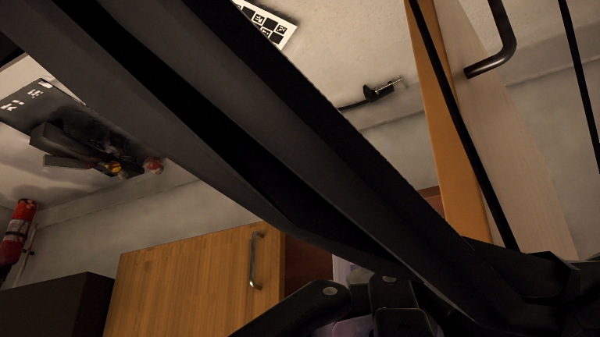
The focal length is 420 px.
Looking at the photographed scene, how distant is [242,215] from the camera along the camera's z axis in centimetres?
134.0

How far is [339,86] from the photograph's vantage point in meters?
1.228

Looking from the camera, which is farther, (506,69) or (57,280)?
(506,69)

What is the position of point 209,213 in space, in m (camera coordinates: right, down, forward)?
(-0.308, 0.153, 1.419)

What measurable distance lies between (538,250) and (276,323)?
9.88 inches

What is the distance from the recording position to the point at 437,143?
222mm

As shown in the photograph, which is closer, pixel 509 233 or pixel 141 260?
pixel 509 233

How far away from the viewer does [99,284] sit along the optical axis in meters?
0.947

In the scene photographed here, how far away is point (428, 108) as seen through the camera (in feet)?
0.771

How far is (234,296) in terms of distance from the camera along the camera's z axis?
788 millimetres

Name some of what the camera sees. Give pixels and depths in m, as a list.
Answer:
- dark grey block (48, 140): 1.225 m
- black flexible strip (380, 91): 1.224 m

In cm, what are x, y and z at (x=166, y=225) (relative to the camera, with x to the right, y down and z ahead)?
(-48.4, 20.7, 150.2)

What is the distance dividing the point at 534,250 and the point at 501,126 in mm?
110

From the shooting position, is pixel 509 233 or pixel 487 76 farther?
pixel 487 76

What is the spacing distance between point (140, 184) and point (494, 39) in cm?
134.7

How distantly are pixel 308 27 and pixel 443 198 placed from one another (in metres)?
0.910

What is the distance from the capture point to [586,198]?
2.884 ft

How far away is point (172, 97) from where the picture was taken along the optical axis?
0.97 inches
